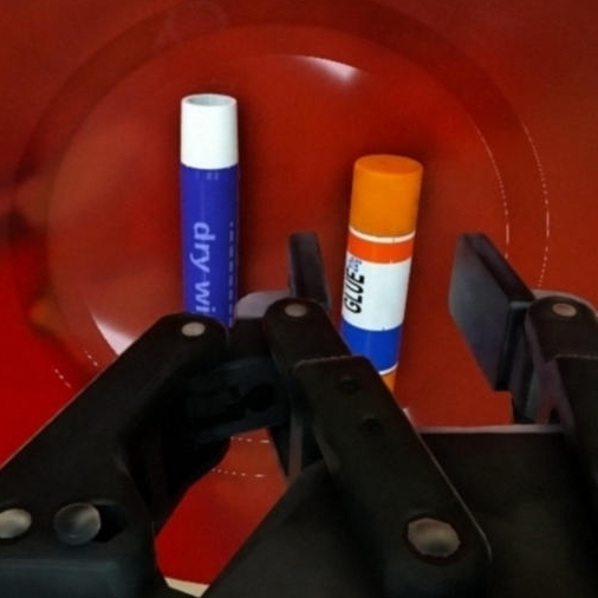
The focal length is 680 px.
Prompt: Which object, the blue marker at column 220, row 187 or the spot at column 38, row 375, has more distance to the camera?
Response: The spot at column 38, row 375.

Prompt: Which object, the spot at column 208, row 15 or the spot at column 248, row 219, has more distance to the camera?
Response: The spot at column 248, row 219.

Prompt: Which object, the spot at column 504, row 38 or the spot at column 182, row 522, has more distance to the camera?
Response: The spot at column 182, row 522.

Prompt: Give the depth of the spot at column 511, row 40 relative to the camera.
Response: 18.4 cm.

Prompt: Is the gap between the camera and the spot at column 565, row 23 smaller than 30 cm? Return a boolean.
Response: True

